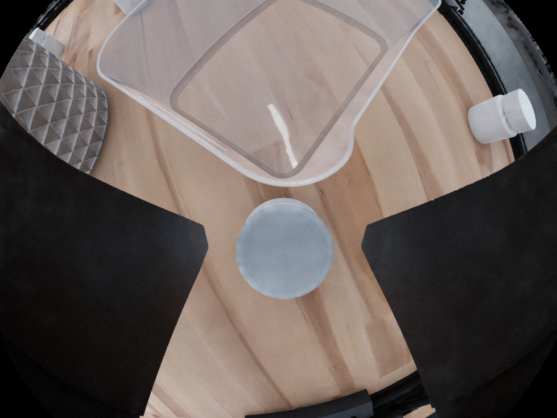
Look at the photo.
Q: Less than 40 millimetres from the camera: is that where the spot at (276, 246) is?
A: No
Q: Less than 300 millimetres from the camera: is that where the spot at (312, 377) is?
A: Yes
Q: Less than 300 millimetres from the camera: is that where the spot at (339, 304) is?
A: Yes
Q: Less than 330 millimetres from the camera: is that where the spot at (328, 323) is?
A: Yes
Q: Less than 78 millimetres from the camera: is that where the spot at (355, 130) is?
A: No
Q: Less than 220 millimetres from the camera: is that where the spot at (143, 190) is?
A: Yes
